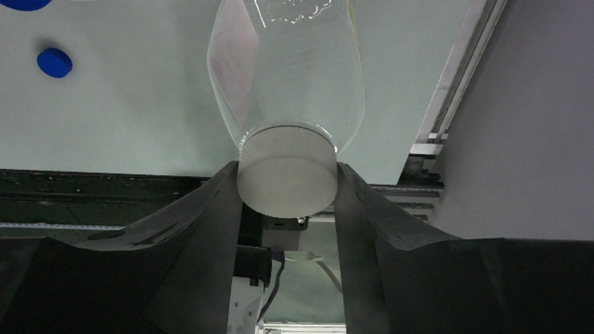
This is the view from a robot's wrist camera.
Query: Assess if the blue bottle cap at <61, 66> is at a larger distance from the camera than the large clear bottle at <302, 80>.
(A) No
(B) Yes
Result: (B)
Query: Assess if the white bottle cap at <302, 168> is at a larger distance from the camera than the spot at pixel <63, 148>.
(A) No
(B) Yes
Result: (A)
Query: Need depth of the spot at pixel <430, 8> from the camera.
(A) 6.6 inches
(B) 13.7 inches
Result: (B)
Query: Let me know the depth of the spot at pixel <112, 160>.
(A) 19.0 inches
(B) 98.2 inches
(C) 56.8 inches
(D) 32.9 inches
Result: (A)
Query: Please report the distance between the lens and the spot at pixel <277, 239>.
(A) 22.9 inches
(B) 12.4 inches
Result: (A)
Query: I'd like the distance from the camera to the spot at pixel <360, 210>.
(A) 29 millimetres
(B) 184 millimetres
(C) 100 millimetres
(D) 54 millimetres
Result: (C)
